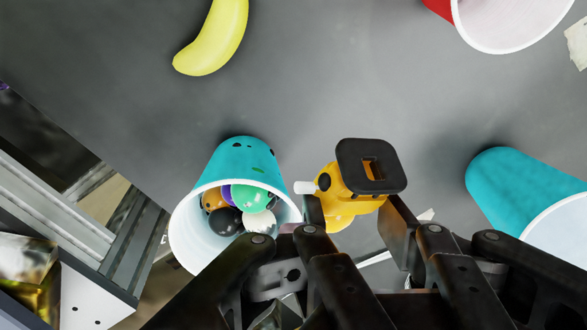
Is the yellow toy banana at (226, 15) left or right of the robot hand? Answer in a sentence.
In this image, the yellow toy banana sits on the gripper's left.
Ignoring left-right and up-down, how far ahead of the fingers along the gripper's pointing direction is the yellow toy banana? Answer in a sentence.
The axial distance from the jaws to the yellow toy banana is 124mm.
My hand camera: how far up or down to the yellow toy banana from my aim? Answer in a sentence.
Aligning the fingers with the yellow toy banana, as seen in the wrist camera, takes a vertical move of 101mm up.
